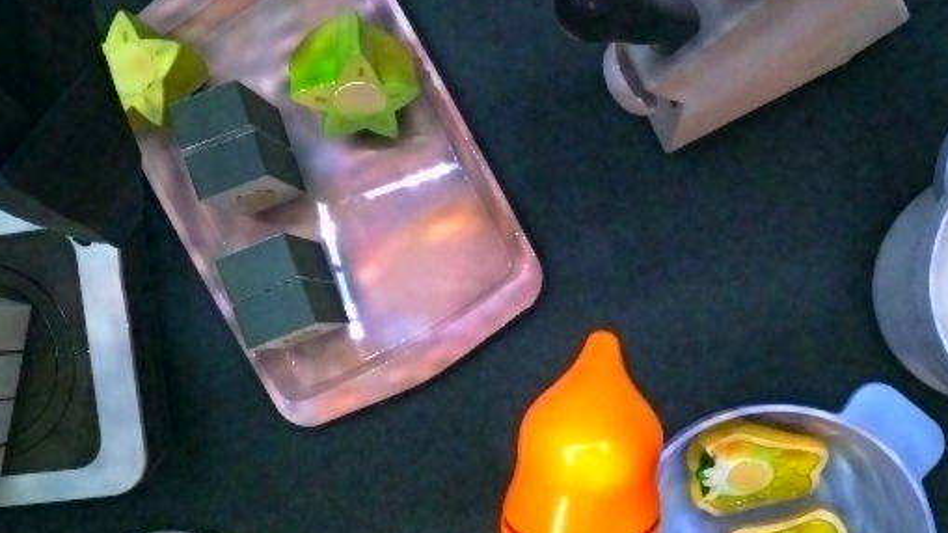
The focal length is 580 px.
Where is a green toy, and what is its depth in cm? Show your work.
Pixel: (358, 82)
Edges: (322, 115), (396, 41)
Size in the image = √((396 - 322)² + (115 - 41)²) = 105 px
Physical size ≈ 4.8 cm
Distance = focal length × physical size / size in the image = 580 × 4.8 / 105 = 26.5 cm
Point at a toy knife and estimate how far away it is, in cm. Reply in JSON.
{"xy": [583, 6], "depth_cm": 12.3}
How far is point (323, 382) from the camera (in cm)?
29.2
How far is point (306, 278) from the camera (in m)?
0.26
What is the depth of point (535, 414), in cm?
13.4
